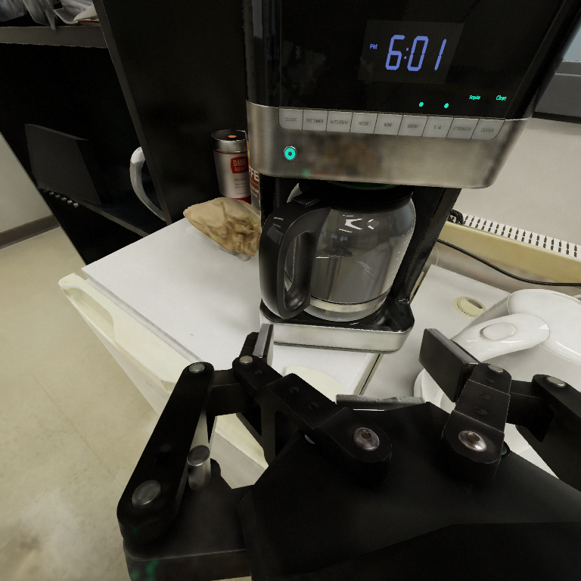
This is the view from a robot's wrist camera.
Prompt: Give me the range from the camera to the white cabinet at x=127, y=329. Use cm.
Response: 37.8 centimetres

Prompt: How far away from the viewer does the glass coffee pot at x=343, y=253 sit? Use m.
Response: 0.257 metres

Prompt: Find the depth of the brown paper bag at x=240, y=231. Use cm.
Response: 47.8 centimetres

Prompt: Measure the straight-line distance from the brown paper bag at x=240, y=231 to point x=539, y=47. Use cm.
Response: 40.3 centimetres

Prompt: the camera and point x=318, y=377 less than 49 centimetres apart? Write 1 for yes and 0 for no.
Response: 1

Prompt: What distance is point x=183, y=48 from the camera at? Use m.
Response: 0.473 metres

